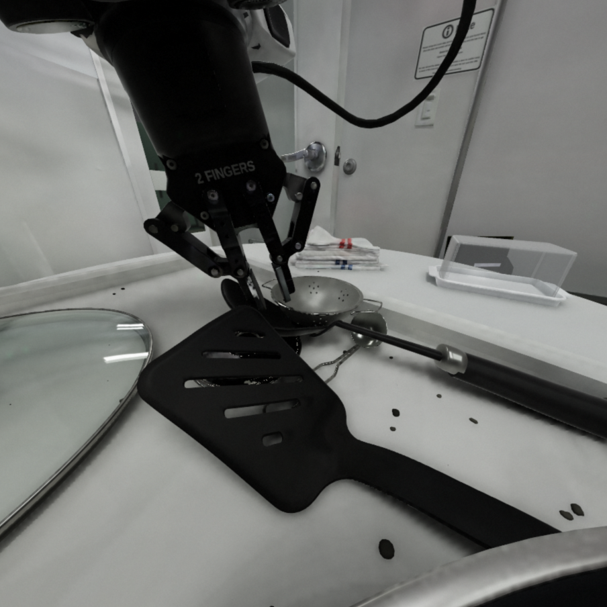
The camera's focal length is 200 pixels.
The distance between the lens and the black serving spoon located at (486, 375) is 13 cm.
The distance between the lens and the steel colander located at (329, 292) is 25 cm.
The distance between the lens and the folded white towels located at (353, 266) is 40 cm.
